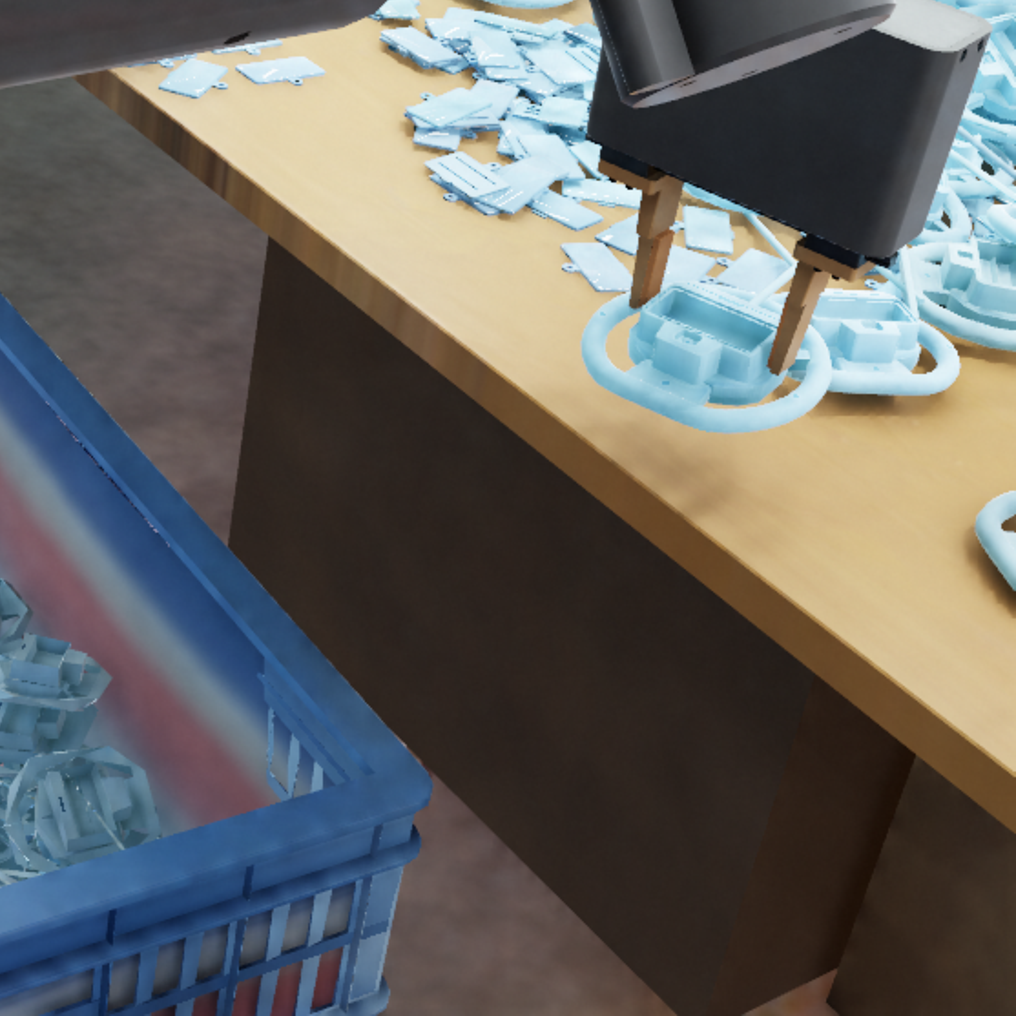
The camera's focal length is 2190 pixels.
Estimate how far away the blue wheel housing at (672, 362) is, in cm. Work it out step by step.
Actual size ≈ 10.4 cm
Edges: (590, 375), (822, 340)
Apparent size = sqrt((822 - 590)^2 + (375 - 340)^2) = 235 px
Depth = focal length * actual size / apparent size = 2190 * 10.4 / 235 = 96.9 cm
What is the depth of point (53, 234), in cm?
270.5
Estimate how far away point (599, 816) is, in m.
1.761
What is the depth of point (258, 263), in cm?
271.1
